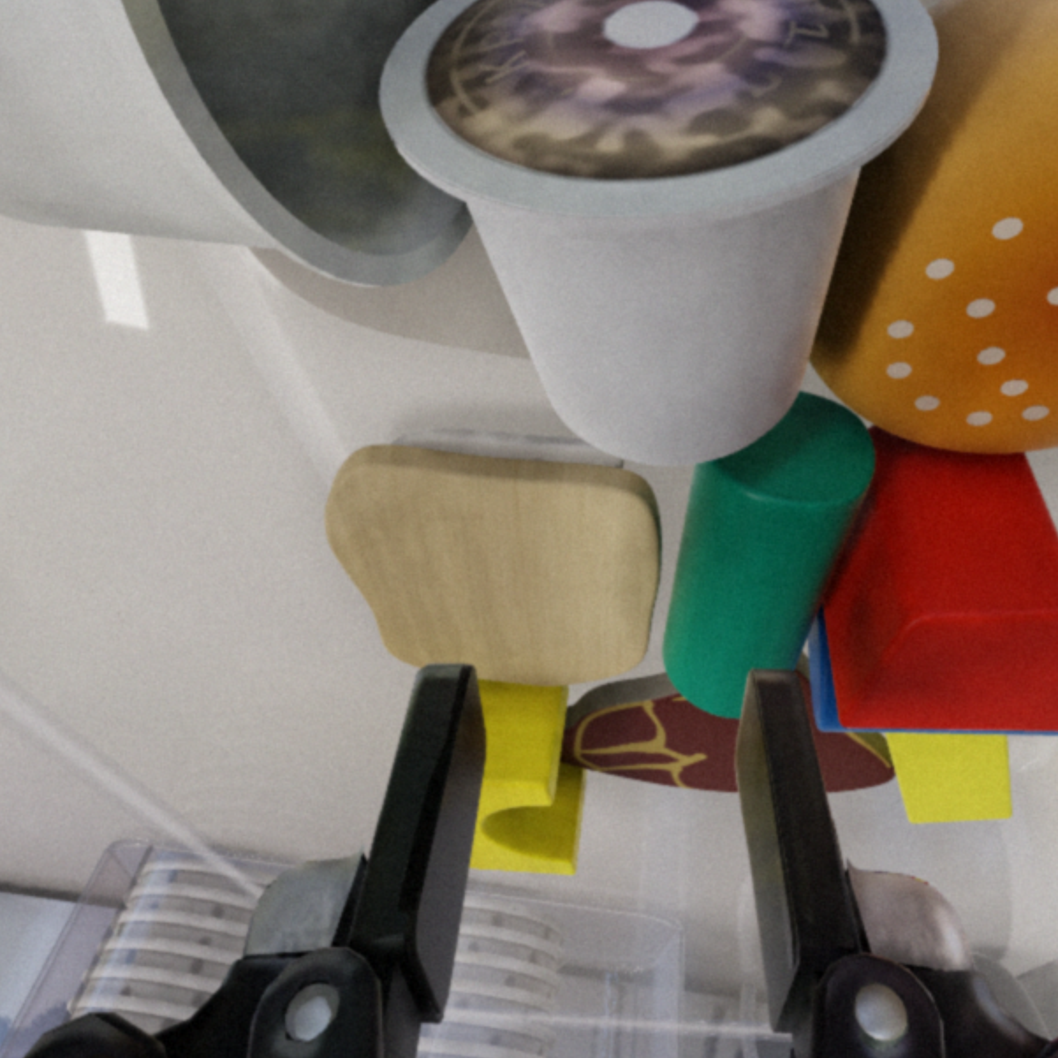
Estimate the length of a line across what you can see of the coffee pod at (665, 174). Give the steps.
Real size ~ 4.6 cm
Edges: (390, 54), (837, 249)
Apparent size = sqrt((837 - 390)**2 + (249 - 54)**2) = 488 px
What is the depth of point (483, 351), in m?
0.13
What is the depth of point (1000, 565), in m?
0.11
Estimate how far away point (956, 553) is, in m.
0.12
